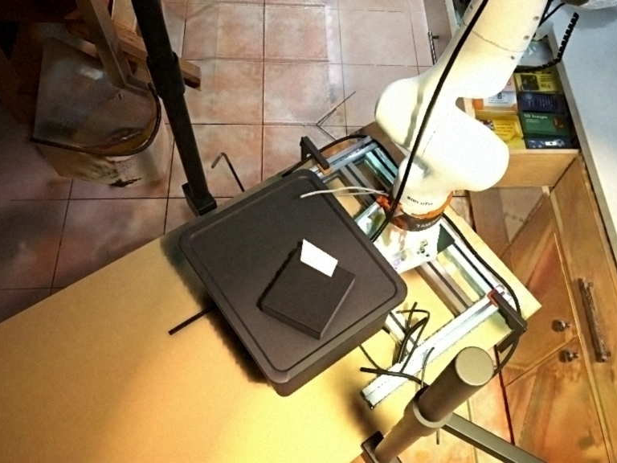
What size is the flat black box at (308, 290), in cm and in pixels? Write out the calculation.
True span ≈ 14.1 cm
Edges: (288, 325), (330, 255)
Span in pixels = √((330 - 288)² + (325 - 255)²) = 82 px
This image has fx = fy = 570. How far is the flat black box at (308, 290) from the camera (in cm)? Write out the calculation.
Distance from the camera = focal length × true span / span in pixels = 570 × 14.1 / 82 = 98.0 cm
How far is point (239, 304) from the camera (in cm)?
100.2
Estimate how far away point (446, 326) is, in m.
1.195
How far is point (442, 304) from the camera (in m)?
1.261
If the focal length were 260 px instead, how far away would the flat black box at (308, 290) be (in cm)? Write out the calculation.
Distance from the camera = focal length × true span / span in pixels = 260 × 14.1 / 82 = 44.7 cm
